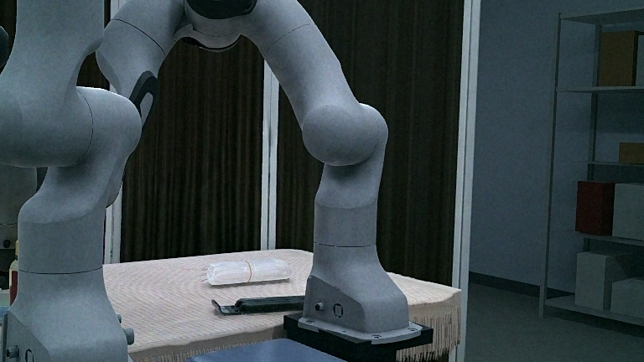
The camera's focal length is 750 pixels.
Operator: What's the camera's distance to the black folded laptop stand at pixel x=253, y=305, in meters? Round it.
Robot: 1.4 meters.
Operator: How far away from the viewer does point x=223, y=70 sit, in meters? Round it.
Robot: 2.2 meters.
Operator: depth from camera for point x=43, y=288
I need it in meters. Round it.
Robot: 1.0 meters.
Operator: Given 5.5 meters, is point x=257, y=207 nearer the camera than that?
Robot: Yes.
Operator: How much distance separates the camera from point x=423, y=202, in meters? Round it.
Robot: 2.3 meters.
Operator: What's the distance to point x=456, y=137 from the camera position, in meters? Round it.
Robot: 2.3 meters.
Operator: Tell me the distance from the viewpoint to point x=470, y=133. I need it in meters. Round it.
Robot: 2.3 meters.
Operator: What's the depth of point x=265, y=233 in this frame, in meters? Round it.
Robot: 2.2 meters.
